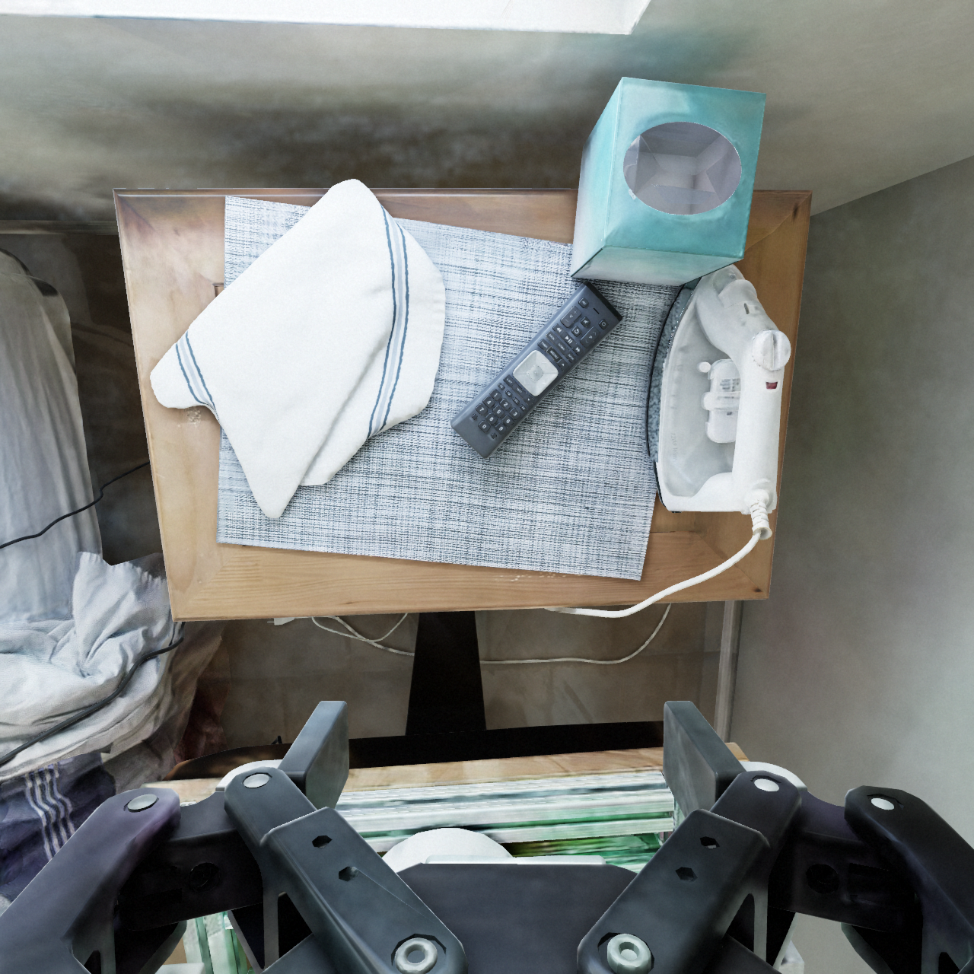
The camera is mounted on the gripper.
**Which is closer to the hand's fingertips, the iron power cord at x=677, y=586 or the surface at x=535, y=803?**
the iron power cord at x=677, y=586

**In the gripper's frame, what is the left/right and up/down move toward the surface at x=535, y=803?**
right 39 mm, then down 251 mm

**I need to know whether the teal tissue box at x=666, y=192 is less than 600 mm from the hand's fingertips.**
yes

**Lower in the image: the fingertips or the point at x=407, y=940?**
the point at x=407, y=940

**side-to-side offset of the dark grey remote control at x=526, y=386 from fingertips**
right 32 mm

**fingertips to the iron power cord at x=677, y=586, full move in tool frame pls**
right 160 mm, then down 43 mm, then forward 342 mm

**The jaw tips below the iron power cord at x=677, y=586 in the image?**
yes

